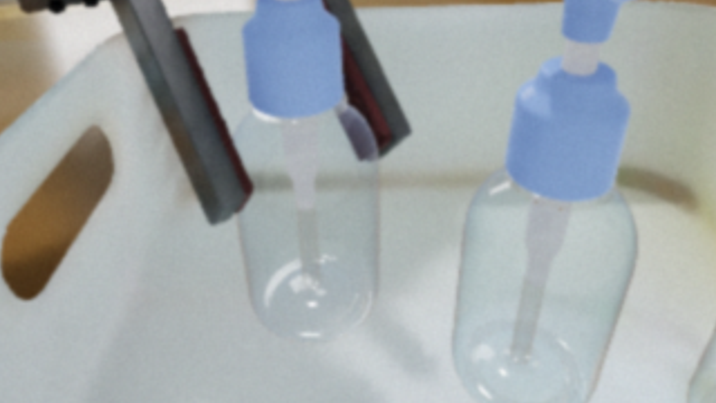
**Question:** Work out how far the blue pump cap at 567,124 is from the camera's viewpoint. In mm, please.
**Answer:** 92 mm.

**Question:** i wonder if the clear small bottle at 321,186 is wider than 48 mm
**Answer:** No.

**Question:** depth of the clear small bottle at 321,186
In mm, please.
**Answer:** 111 mm.

